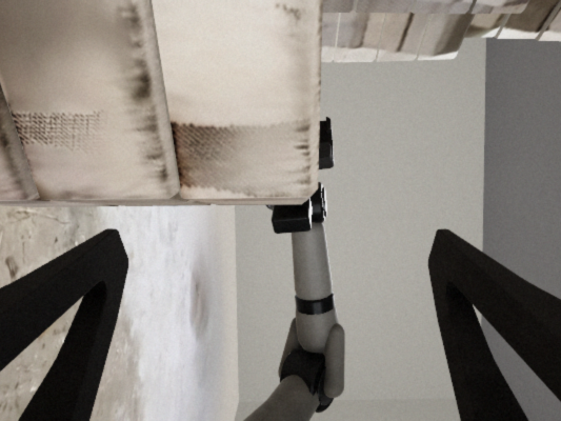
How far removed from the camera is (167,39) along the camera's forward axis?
0.582 ft

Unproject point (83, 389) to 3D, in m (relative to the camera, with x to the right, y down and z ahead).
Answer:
(-0.047, 0.043, 0.100)

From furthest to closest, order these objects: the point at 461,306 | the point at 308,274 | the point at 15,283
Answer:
the point at 308,274, the point at 461,306, the point at 15,283

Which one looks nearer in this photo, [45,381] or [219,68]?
[45,381]

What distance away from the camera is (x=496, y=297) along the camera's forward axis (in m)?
0.08

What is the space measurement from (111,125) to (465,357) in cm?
17.7

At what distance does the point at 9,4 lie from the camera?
0.566 ft

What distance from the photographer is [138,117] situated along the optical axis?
19.4 centimetres

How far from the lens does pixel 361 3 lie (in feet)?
1.64

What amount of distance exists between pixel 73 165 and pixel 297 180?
11.2 cm

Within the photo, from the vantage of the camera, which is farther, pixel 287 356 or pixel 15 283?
pixel 287 356

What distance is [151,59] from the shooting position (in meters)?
0.18

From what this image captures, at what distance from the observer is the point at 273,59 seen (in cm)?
18.0

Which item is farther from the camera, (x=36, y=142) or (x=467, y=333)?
(x=36, y=142)

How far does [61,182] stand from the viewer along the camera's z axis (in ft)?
0.69

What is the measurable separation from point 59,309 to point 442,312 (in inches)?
3.68

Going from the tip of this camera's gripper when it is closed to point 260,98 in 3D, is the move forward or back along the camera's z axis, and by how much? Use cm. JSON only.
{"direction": "forward", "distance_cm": 7.0}

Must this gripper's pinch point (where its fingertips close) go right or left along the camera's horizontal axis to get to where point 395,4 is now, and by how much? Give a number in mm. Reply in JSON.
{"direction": "right", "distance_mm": 143}

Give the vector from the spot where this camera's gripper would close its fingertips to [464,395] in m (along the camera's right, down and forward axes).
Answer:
(0.045, 0.035, -0.022)

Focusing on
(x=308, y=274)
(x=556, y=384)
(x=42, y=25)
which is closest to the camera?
(x=556, y=384)

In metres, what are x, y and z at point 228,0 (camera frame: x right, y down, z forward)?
(-0.021, -0.087, 0.170)

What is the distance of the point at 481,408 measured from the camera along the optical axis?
92 millimetres

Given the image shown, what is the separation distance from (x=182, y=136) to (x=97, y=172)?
49mm

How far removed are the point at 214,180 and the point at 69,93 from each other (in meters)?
0.08

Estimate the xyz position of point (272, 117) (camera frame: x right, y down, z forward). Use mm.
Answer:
(-4, -44, 193)

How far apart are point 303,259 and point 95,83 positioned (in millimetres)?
472

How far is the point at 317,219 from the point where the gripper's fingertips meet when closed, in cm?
49.7
